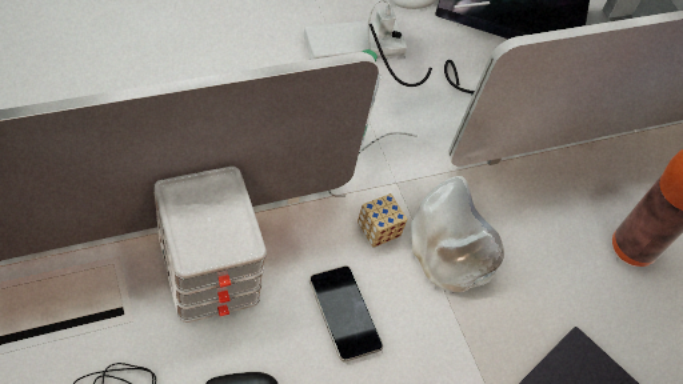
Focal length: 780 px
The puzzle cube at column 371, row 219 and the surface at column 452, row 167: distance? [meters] It comes to 0.24 meters.
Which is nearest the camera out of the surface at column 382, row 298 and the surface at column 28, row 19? The nearer one is the surface at column 382, row 298.
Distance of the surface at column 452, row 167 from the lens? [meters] It's 1.47 meters away.
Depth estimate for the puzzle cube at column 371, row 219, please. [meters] Depth: 1.31 meters.
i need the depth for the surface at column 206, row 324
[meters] That's 1.23 meters.
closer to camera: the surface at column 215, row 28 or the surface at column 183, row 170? Closer: the surface at column 183, row 170
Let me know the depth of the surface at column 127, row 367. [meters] The camera is 1.18 meters from the surface at column 127, row 367.
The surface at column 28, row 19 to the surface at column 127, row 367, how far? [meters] It's about 0.75 meters.
